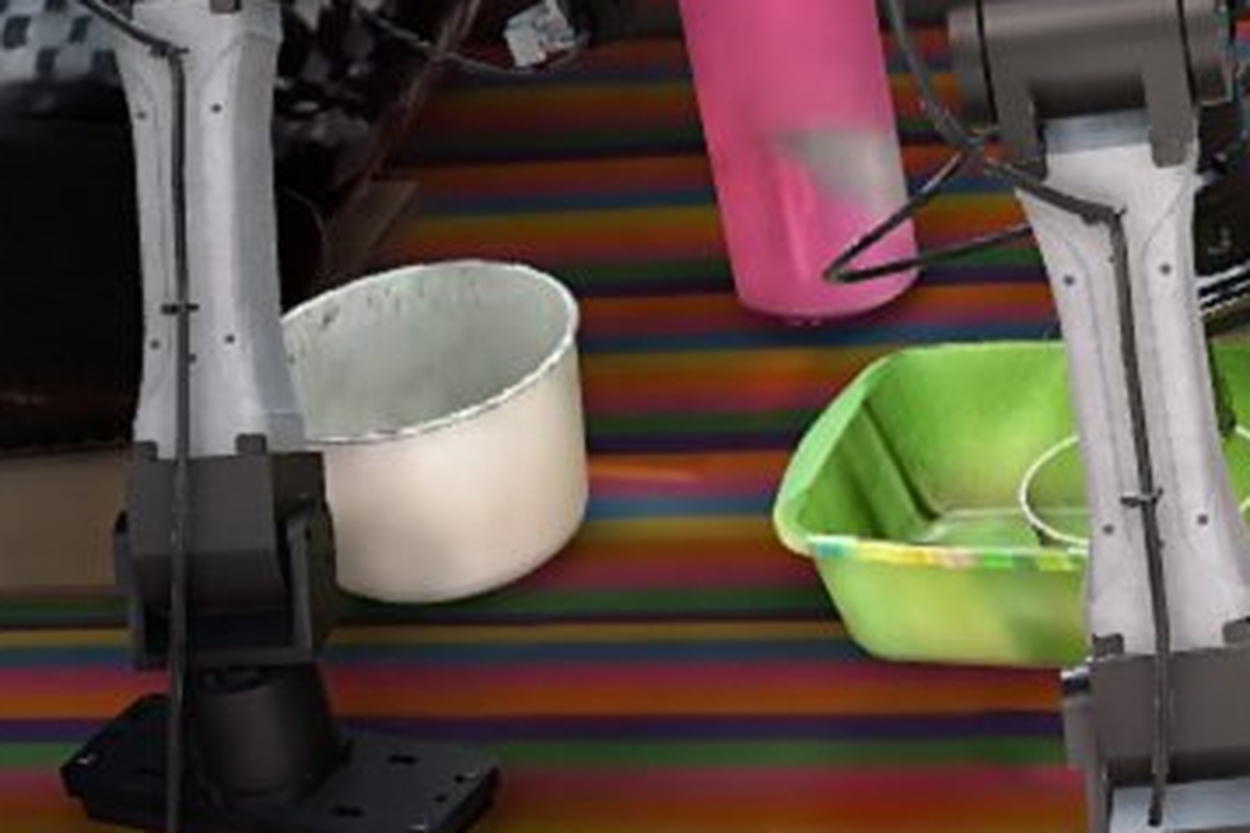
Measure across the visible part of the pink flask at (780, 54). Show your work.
Physical size: about 9.4 cm
Endpoints: (693, 70), (880, 38)
Apparent size = sqrt((880 - 693)^2 + (70 - 38)^2) = 190 px
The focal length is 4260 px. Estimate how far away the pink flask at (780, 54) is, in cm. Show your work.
Distance = focal length * physical size / apparent size = 4260 * 9.4 / 190 = 210.8 cm
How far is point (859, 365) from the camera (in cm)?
211.9
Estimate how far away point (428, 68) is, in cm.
245.9
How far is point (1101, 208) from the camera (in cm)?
145.7
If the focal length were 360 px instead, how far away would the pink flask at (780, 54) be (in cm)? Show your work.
Distance = focal length * physical size / apparent size = 360 * 9.4 / 190 = 17.8 cm
